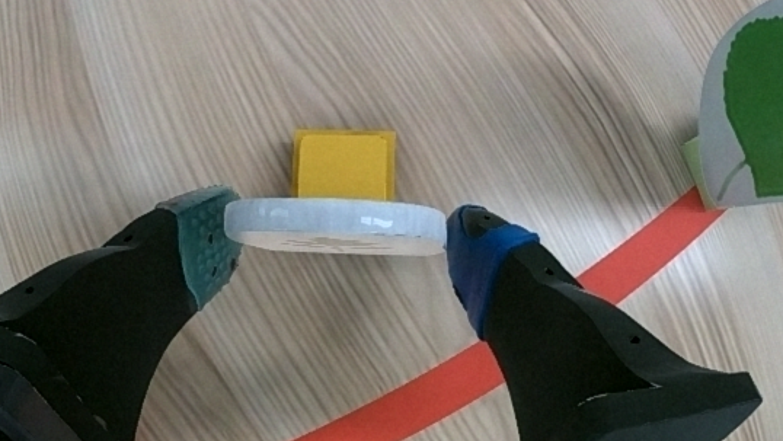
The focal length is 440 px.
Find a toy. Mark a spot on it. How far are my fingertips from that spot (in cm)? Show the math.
Where the fingertips would meet: at (347, 199), depth ~ 12.4 cm
Toy: at (328, 160), depth ~ 13.1 cm
Ahead = object depth - fingertip depth = 13.1 - 12.4 = 0.7 cm
Right of the fingertips ~ -0.7 cm
Down from the fingertips ~ -1.1 cm
Distance = sqrt(ahead**2 + right**2 + down**2) = sqrt(0.7**2 + (-0.7)**2 + (-1.1)**2) = 1.5 cm
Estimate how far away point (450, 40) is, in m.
0.165
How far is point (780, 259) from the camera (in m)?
0.160
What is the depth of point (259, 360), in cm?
15.0
